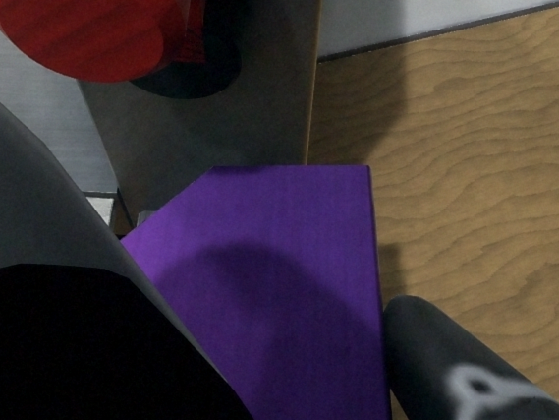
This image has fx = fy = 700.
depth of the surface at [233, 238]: 0.112 m
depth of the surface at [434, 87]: 0.253 m
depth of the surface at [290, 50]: 0.139 m
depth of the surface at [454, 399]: 0.083 m
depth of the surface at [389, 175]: 0.236 m
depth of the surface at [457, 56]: 0.260 m
